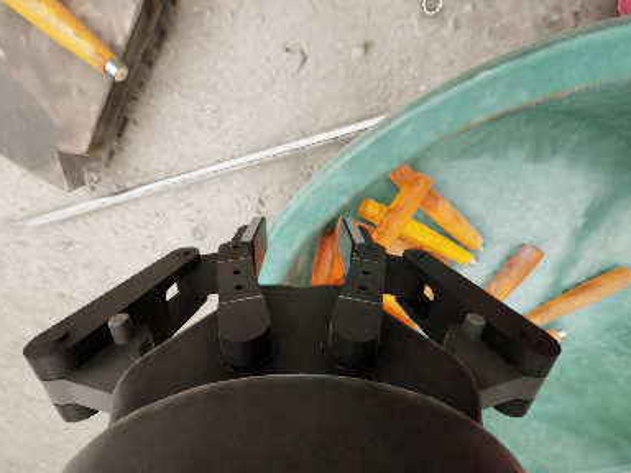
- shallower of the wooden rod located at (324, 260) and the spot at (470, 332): The spot at (470, 332).
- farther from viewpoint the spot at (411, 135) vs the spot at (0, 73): The spot at (0, 73).
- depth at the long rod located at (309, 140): 32.2 centimetres.
